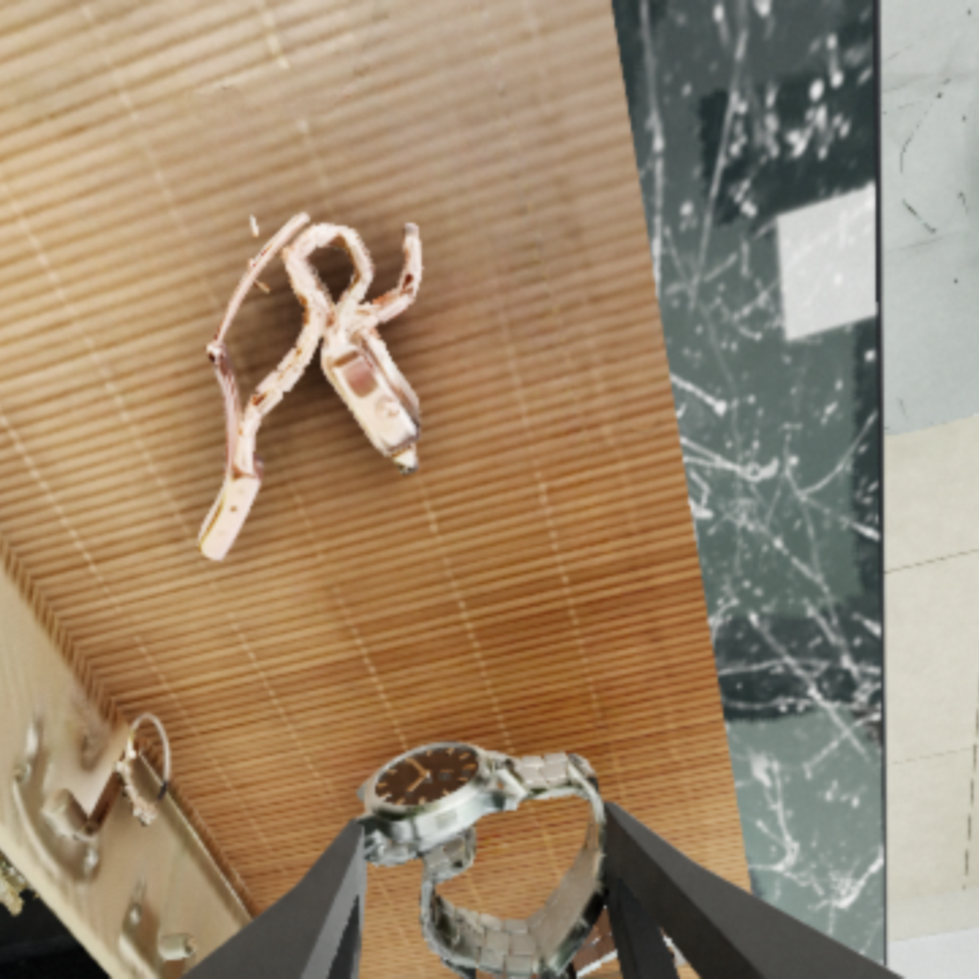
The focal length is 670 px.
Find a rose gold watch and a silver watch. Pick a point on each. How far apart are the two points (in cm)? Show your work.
Rose gold watch: pixel (352, 346), depth: about 10.7 cm
Silver watch: pixel (425, 819), depth: about 13.0 cm
Offset in the image plane: about 8.8 cm
Depth offset = 13.0 - 10.7 = 2.3 cm
Straight-line distance = sqrt(offset in the image plane^2 + depth offset^2) = sqrt(8.8^2 + 2.3^2) = 9.1 cm
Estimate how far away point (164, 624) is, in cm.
15.5
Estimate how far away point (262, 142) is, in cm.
11.0
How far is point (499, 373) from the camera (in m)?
0.13
